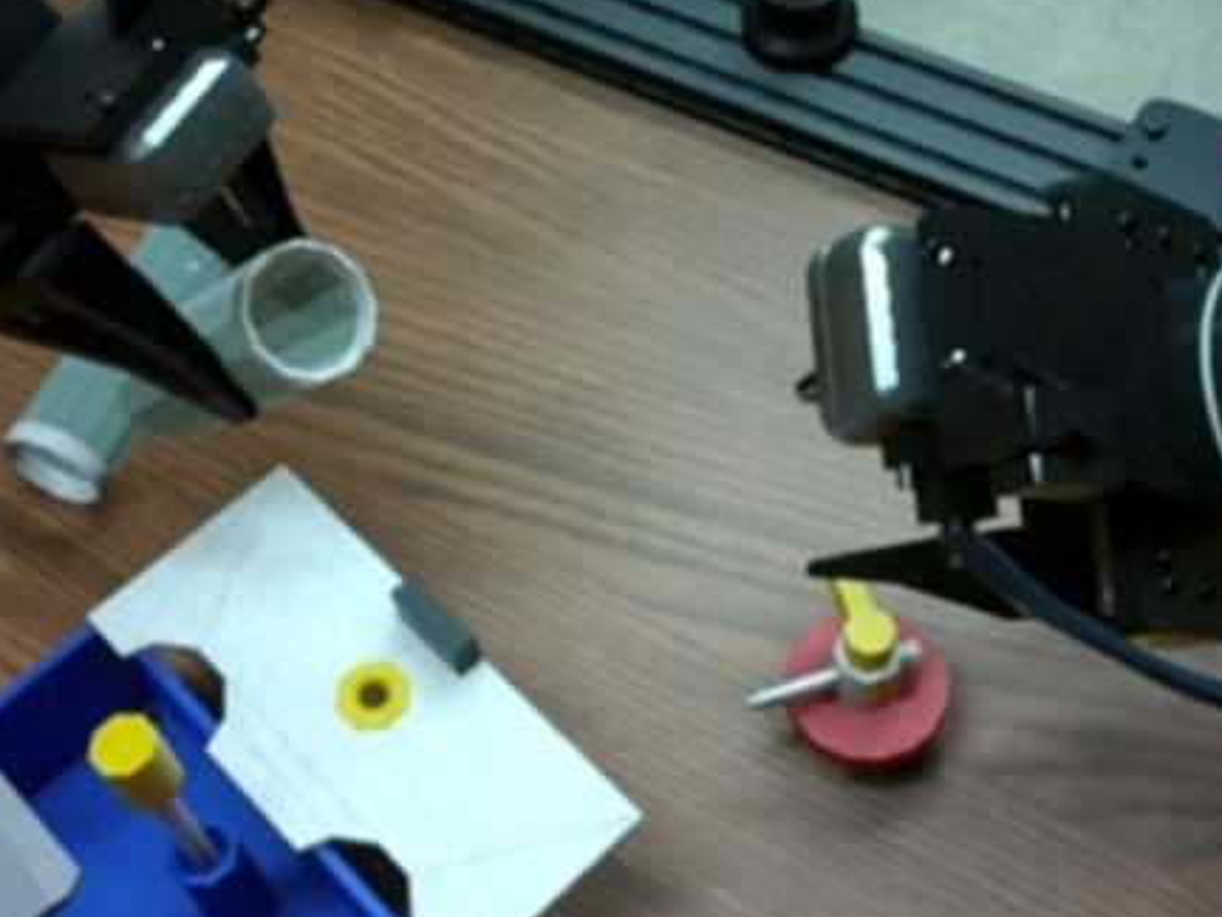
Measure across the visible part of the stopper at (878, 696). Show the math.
True size: about 5.4 cm
Opposite edges: (797, 639), (935, 737)
Size in the image = sqrt((935 - 797)^2 + (737 - 639)^2) = 169 px
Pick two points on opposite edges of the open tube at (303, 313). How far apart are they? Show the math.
True size: about 4.5 cm
Opposite edges: (224, 364), (364, 275)
Size in the image = sqrt((364 - 224)^2 + (364 - 275)^2) = 166 px
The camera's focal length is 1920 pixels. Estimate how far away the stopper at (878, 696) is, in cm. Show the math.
Distance from the camera = focal length * true size / size in the image = 1920 * 5.4 / 169 = 61.3 cm
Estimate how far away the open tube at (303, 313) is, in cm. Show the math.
Distance from the camera = focal length * true size / size in the image = 1920 * 4.5 / 166 = 52.0 cm
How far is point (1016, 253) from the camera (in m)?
0.376
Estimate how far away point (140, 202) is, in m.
0.446
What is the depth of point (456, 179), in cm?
77.3
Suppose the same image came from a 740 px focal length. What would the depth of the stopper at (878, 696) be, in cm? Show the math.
Distance from the camera = focal length * true size / size in the image = 740 * 5.4 / 169 = 23.6 cm
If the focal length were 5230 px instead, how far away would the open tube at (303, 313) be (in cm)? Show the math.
Distance from the camera = focal length * true size / size in the image = 5230 * 4.5 / 166 = 141.8 cm
